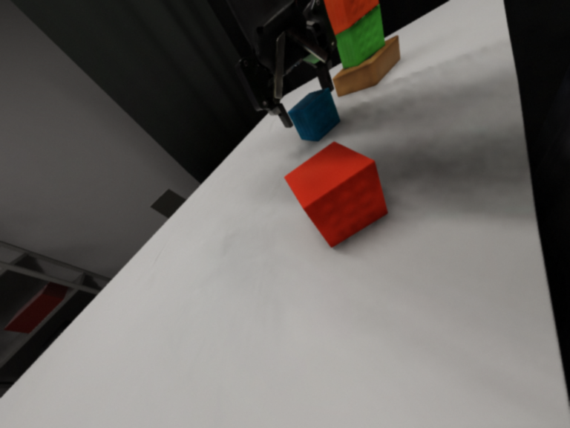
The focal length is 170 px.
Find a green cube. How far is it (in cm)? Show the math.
Pixel: (355, 50)
Edge pixels: (352, 24), (373, 53)
Size in the image = √((373 − 352)² + (53 − 24)²) = 36 px
True size ≈ 5.8 cm
Distance from the camera = focal length × true size / size in the image = 170 × 5.8 / 36 = 27.4 cm
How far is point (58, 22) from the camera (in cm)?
51.5
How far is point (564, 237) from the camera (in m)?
0.154
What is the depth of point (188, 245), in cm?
29.9
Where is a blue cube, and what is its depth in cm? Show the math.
Pixel: (320, 113)
Edge pixels: (295, 127), (335, 105)
Size in the image = √((335 − 295)² + (127 − 105)²) = 46 px
True size ≈ 7.3 cm
Distance from the camera = focal length × true size / size in the image = 170 × 7.3 / 46 = 27.0 cm
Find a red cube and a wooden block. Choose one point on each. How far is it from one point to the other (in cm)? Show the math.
Red cube: pixel (349, 191), depth ≈ 11.4 cm
Wooden block: pixel (380, 60), depth ≈ 29.0 cm
Gap in the image plane ≈ 27.4 cm
Depth gap = 29.0 − 11.4 = 17.6 cm
Straight-line distance = √(gap in the image plane² + depth gap²) = √(27.4² + 17.6²) = 32.6 cm
